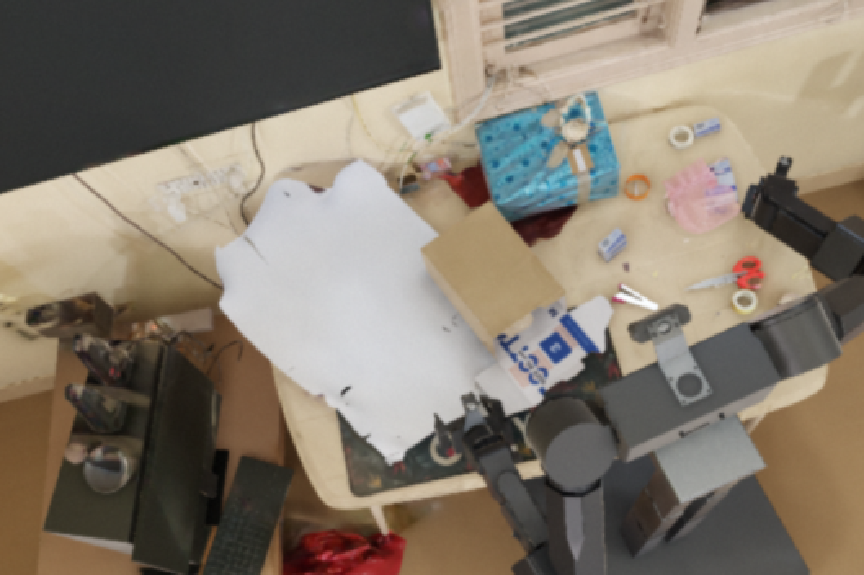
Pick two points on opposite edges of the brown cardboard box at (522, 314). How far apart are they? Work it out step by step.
Physical span: about 42.4 cm
Edges: (453, 225), (571, 378)
Apparent span = sqrt((571 - 453)^2 + (378 - 225)^2) = 193 px
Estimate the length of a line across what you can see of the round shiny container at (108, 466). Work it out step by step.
Physical span: about 10.4 cm
Edges: (106, 444), (106, 493)
Apparent span = 493 - 444 = 49 px
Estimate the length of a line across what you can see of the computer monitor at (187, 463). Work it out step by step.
Physical span: about 48.1 cm
Edges: (170, 571), (202, 371)
Apparent span = sqrt((202 - 170)^2 + (571 - 371)^2) = 203 px
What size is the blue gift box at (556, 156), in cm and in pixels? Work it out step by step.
Physical span: about 28.7 cm
Edges: (485, 177), (612, 140)
Apparent span = sqrt((612 - 485)^2 + (177 - 140)^2) = 132 px
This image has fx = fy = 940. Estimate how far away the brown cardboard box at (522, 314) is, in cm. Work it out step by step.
Depth = focal length * physical span / apparent span = 940 * 42.4 / 193 = 206.5 cm
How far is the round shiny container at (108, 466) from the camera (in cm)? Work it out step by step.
Depth = focal length * physical span / apparent span = 940 * 10.4 / 49 = 199.5 cm
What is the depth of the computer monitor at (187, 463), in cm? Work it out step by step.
Depth = focal length * physical span / apparent span = 940 * 48.1 / 203 = 222.7 cm
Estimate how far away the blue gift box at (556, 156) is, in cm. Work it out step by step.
Depth = focal length * physical span / apparent span = 940 * 28.7 / 132 = 204.4 cm
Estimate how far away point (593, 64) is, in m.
2.044
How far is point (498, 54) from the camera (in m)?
2.016
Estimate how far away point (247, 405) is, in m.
2.498
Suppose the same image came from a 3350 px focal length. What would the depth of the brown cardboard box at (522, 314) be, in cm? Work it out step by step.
Depth = focal length * physical span / apparent span = 3350 * 42.4 / 193 = 736.0 cm
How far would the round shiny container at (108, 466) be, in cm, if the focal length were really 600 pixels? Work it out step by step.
Depth = focal length * physical span / apparent span = 600 * 10.4 / 49 = 127.3 cm
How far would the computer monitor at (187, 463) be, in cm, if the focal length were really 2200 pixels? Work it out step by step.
Depth = focal length * physical span / apparent span = 2200 * 48.1 / 203 = 521.3 cm
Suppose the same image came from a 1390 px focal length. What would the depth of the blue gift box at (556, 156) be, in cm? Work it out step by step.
Depth = focal length * physical span / apparent span = 1390 * 28.7 / 132 = 302.2 cm
